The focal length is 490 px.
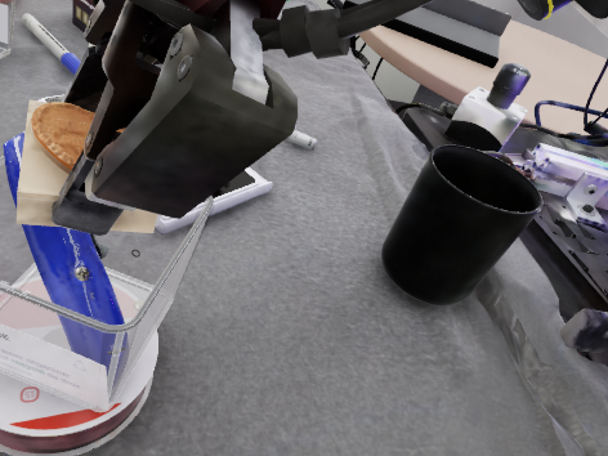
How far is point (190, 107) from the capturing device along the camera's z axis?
98 millimetres

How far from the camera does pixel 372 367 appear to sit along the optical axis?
0.333m

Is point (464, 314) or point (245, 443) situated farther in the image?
point (464, 314)

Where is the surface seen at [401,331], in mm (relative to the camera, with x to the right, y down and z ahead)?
(70, 76, 367)

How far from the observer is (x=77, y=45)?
0.558 meters

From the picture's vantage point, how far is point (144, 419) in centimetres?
25.6

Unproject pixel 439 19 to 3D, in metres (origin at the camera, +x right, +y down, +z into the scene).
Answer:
(0.326, -0.506, 1.213)

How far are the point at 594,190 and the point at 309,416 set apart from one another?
0.451m

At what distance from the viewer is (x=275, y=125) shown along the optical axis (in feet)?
0.354

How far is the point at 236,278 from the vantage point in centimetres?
35.4

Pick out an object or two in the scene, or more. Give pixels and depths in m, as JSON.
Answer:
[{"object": "black cup", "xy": [448, 241], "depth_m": 0.351}, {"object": "white marker", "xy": [39, 30], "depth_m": 0.533}, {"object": "dark red ribbon spool", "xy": [25, 423], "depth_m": 0.209}]

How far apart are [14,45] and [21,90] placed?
0.330 feet

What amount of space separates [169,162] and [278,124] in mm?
29

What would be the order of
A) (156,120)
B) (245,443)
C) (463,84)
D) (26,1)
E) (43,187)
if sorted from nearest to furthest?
(156,120) → (43,187) → (245,443) → (26,1) → (463,84)

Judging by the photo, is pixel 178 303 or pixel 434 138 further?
pixel 434 138

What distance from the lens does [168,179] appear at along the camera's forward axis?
0.406ft

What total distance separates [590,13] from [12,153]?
23.2 centimetres

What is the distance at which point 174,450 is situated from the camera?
24.9 centimetres
